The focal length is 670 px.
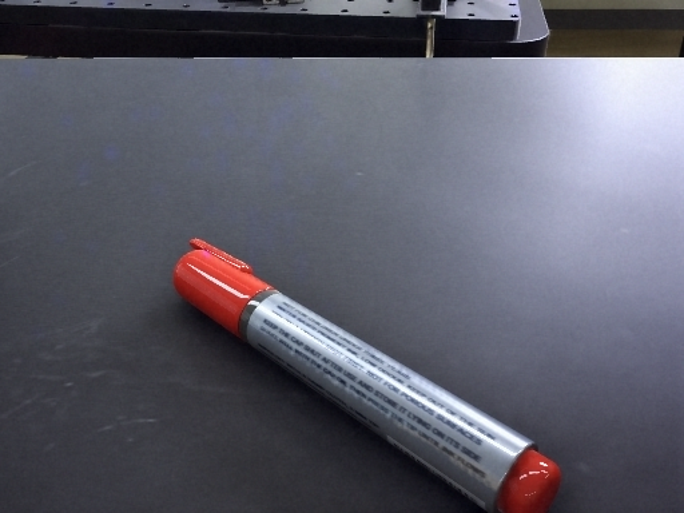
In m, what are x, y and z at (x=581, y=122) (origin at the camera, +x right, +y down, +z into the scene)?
(0.115, -0.064, 0.322)

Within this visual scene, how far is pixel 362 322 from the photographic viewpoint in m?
0.209

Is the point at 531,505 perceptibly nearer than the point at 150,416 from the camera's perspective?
Yes

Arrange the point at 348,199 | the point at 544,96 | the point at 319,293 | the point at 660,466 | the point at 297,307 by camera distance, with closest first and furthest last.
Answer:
the point at 660,466
the point at 297,307
the point at 319,293
the point at 348,199
the point at 544,96

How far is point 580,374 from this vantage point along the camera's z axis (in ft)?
0.617

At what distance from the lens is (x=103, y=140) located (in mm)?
324

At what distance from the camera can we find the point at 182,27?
0.504m

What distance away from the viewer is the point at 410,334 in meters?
0.204

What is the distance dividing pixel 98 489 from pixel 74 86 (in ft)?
0.942

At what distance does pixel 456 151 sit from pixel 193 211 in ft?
0.391

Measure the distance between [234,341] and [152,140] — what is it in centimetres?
15.4

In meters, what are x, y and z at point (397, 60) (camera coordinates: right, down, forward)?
(0.033, -0.116, 0.401)

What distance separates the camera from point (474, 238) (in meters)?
0.245

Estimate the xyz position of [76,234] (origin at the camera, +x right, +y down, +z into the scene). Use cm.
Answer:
(-10.1, -0.8, 25.7)

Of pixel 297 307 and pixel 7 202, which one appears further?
pixel 7 202

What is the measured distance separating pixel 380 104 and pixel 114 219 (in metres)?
0.151

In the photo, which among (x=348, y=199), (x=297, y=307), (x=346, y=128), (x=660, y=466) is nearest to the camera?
(x=660, y=466)

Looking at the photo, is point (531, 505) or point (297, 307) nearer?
point (531, 505)

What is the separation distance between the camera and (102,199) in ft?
0.912

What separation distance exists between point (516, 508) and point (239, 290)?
96 millimetres

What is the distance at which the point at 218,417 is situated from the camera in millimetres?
180

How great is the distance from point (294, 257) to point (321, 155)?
0.079 m

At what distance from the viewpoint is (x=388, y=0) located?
0.511 metres
